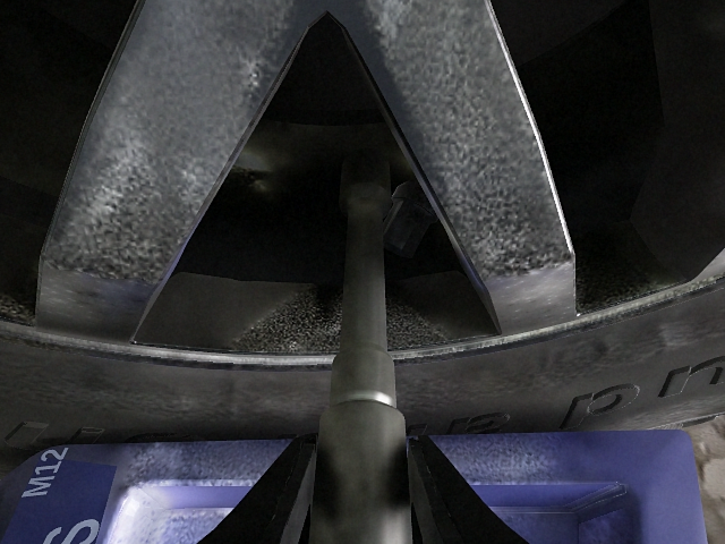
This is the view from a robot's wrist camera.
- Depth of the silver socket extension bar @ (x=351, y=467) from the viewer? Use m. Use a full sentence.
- The depth of the silver socket extension bar @ (x=351, y=467) is 0.081 m.
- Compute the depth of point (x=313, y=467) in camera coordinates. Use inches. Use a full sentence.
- Point (x=313, y=467) appears at a camera distance of 3.4 in.
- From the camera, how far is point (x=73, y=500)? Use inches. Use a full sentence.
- Measured from the camera, point (x=73, y=500) is 5.8 in away.
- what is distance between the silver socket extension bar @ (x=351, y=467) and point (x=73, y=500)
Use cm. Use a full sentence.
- The direct distance between the silver socket extension bar @ (x=351, y=467) and point (x=73, y=500) works out to 13.0 cm.
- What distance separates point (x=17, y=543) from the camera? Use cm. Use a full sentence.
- The camera is separated from point (x=17, y=543) by 13.7 cm.
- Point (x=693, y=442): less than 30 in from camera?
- Yes
